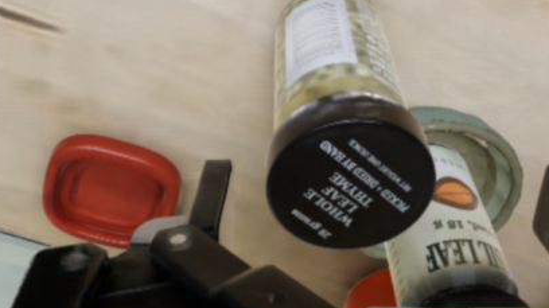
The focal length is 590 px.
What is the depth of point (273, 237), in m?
0.334
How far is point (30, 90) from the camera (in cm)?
26.9
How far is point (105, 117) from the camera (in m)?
0.279
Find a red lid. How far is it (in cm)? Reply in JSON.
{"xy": [143, 188], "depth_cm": 30.3}
